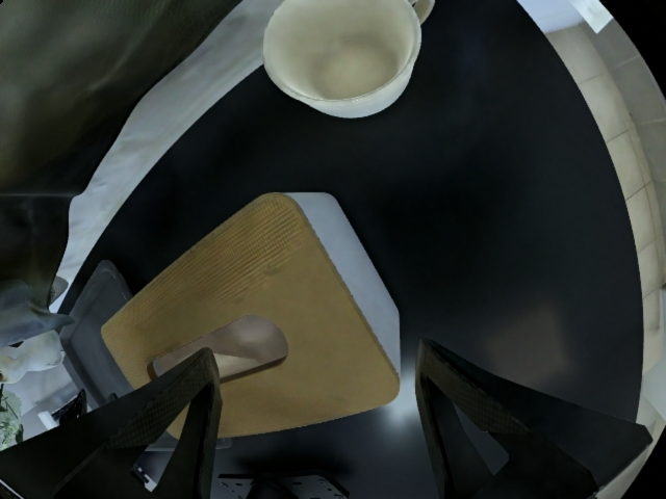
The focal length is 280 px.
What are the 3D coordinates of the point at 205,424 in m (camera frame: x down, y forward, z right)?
(0.059, 0.076, -0.043)

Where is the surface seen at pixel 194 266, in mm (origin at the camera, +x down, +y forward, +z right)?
(9, 140, -75)

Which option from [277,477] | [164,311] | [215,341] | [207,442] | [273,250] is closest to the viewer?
[207,442]

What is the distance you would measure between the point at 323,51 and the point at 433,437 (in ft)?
0.768

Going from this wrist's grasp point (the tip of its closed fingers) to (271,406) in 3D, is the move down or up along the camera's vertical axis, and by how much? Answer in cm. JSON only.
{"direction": "down", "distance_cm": 5.5}

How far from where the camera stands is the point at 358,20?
0.151 metres

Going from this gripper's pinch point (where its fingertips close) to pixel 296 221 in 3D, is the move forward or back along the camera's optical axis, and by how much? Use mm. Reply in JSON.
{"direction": "forward", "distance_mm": 28}

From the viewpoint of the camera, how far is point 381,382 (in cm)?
13.1

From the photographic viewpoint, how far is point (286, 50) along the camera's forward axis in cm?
15.2

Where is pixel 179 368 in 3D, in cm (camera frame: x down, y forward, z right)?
(3.6, 7.2, -4.6)

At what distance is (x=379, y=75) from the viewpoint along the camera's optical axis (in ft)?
0.576

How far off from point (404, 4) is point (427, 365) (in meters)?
0.175

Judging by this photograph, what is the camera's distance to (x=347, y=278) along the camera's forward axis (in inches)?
5.35

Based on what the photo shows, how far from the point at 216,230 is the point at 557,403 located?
14.5 centimetres

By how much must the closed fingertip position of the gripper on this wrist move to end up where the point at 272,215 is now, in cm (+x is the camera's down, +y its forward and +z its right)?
(-5.5, 3.0, -2.0)

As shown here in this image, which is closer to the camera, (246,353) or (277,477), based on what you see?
(246,353)

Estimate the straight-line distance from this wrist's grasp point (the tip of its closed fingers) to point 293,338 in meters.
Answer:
0.043

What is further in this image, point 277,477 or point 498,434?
point 277,477

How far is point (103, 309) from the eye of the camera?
0.308 metres

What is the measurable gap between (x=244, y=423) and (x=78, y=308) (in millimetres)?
362

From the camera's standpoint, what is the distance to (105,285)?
29.3 cm

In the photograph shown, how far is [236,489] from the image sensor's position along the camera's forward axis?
0.301 m

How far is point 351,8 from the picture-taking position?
141mm

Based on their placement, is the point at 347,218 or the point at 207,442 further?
the point at 347,218

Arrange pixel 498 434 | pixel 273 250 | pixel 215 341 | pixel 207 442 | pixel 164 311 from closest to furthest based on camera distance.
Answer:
pixel 498 434
pixel 207 442
pixel 273 250
pixel 164 311
pixel 215 341

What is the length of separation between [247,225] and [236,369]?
106mm

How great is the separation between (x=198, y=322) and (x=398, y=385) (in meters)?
0.115
